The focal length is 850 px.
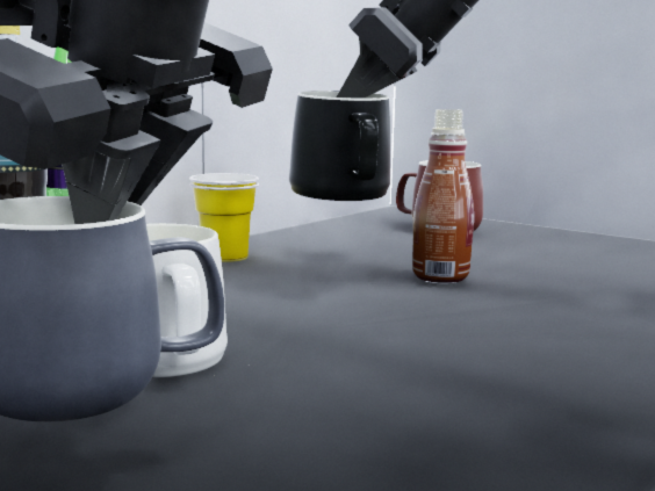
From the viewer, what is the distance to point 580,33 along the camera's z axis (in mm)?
1138

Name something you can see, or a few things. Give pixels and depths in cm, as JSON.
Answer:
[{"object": "yellow paper cup", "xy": [231, 207], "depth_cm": 89.3}, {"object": "black mug", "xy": [332, 168], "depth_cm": 74.6}, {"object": "grey mug", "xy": [19, 259], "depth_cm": 34.2}, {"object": "brown coffee bottle", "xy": [444, 236], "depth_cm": 81.5}]

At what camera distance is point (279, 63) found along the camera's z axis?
3.536 ft

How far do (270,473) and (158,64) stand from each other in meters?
0.211

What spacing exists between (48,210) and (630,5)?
2.971 feet

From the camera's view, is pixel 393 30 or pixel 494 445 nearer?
pixel 494 445

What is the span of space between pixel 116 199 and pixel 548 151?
0.900 metres

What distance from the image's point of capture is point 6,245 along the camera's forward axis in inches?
13.49

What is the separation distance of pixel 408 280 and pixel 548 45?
48.9 centimetres

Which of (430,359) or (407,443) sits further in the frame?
(430,359)

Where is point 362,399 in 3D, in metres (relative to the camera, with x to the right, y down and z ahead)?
(0.022, 0.097, 0.534)

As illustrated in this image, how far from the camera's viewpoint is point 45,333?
1.132 ft

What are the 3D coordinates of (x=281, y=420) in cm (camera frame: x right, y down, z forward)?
(-2.7, 10.3, 49.9)

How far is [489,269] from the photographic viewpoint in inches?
35.49

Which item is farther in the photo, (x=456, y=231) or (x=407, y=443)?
(x=456, y=231)

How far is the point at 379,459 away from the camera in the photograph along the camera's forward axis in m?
0.452

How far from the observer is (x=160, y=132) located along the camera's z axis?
40.2 centimetres

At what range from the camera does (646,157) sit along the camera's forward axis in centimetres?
111.4
